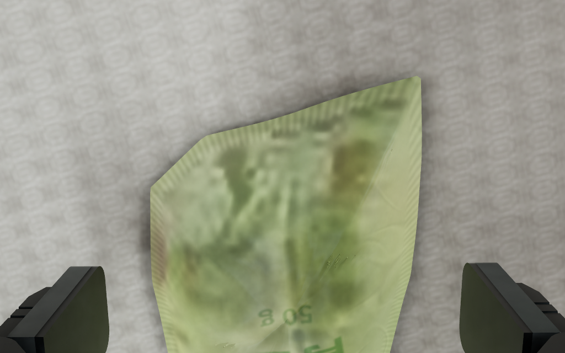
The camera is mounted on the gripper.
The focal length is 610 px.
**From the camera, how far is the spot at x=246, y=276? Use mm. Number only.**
156

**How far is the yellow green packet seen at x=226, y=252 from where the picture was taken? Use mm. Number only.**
157

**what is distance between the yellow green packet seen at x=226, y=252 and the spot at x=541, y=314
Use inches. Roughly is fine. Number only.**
3

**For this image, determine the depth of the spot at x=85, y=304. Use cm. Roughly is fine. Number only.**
13

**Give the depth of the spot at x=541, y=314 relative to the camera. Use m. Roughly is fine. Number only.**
0.12

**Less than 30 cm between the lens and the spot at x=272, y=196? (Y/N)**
Y

